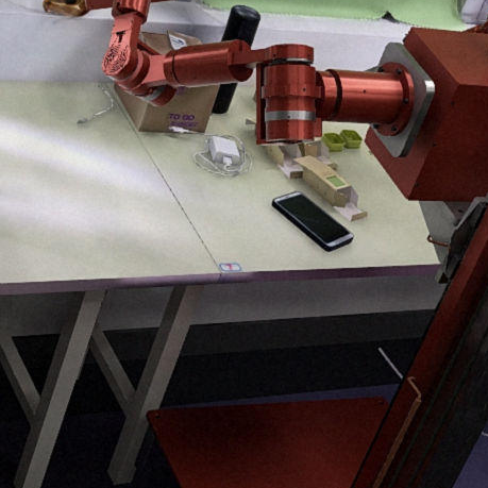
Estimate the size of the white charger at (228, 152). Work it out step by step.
Real size ≈ 6.2 cm
Edge pixels: (209, 148), (240, 155)
Apparent size = sqrt((240 - 209)^2 + (155 - 148)^2) = 32 px
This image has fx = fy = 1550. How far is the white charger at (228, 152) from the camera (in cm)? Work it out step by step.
Distance from the camera = focal length * real size / apparent size = 1550 * 6.2 / 32 = 300.3 cm
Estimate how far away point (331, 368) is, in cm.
381.7
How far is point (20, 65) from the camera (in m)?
2.920
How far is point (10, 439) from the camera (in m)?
3.239
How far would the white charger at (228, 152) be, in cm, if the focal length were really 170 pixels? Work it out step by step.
Distance from the camera = focal length * real size / apparent size = 170 * 6.2 / 32 = 32.9 cm
